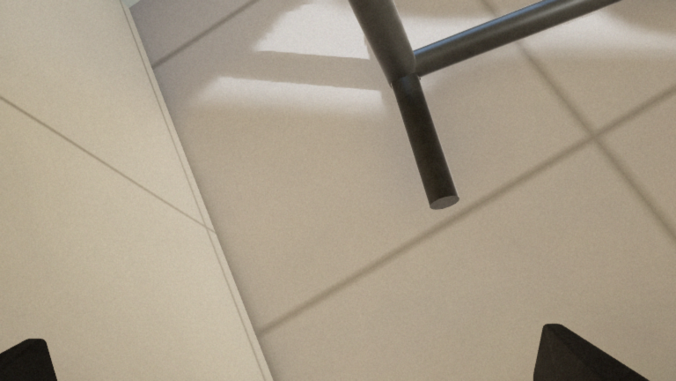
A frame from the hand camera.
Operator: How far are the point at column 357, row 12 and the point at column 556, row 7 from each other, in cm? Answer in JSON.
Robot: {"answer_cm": 22.7}
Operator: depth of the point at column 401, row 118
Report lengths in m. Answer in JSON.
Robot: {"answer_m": 0.684}
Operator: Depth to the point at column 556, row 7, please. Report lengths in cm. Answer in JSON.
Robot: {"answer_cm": 65.5}
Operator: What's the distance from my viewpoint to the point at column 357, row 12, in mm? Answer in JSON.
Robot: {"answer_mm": 582}
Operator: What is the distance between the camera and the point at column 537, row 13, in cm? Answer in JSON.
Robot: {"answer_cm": 66.0}
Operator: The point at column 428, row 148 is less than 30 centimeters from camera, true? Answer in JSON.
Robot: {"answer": false}
